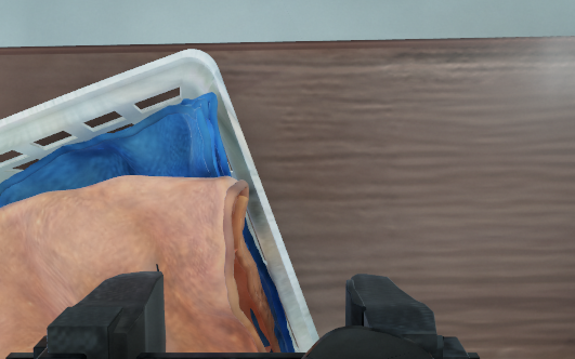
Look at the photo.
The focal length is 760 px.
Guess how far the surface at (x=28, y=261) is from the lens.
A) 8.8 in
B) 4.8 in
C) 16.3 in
A
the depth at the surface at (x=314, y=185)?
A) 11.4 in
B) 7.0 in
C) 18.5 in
A
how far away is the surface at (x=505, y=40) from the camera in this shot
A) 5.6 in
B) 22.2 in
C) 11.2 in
C
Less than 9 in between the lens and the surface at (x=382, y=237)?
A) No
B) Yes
A
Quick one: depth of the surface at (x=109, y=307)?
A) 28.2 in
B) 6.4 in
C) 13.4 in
B
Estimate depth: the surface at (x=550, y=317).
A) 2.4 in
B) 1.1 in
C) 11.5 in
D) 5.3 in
C
